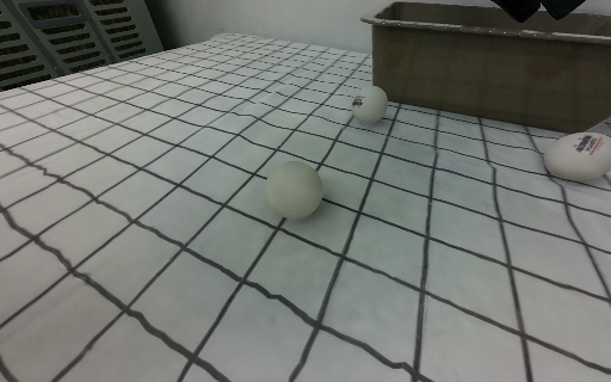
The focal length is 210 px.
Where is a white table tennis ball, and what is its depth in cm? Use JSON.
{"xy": [366, 112], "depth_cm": 22.9}
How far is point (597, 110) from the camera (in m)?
0.215
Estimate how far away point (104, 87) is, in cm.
31.4
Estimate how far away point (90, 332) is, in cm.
10.6
